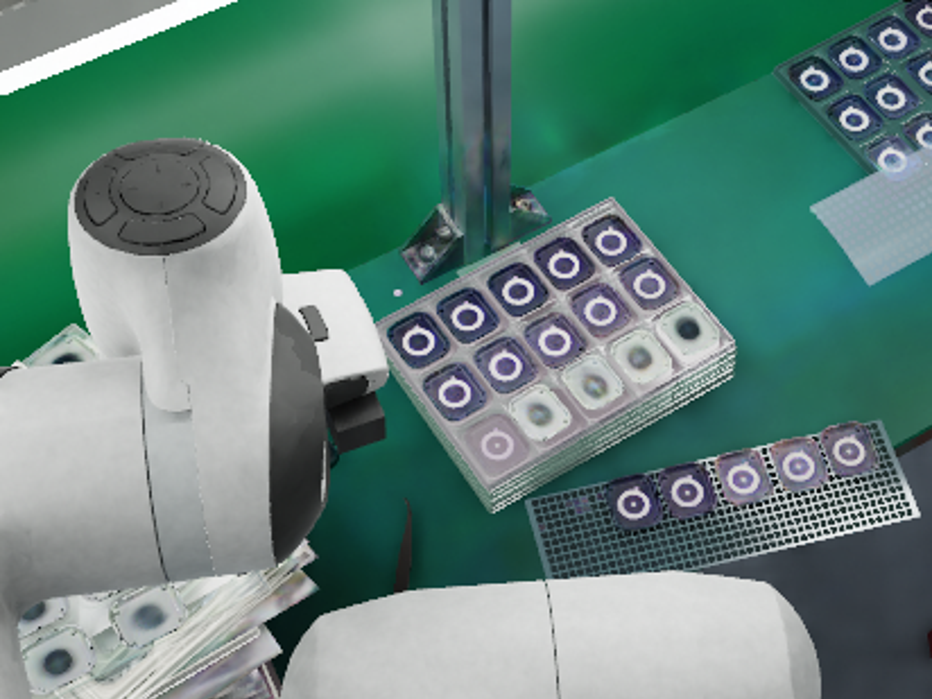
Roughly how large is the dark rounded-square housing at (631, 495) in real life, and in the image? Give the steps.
Physical size ≈ 4.3 cm
Opposite edges: (625, 475), (643, 529)
Apparent size = √((643 - 625)² + (529 - 475)²) = 57 px
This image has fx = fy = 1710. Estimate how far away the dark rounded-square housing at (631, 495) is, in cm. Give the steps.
Depth = focal length · physical size / apparent size = 1710 · 4.3 / 57 = 129.0 cm
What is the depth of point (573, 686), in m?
0.771
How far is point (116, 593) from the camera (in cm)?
101.2
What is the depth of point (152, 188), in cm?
69.4
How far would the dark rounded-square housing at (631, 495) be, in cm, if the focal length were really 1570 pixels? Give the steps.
Depth = focal length · physical size / apparent size = 1570 · 4.3 / 57 = 118.4 cm
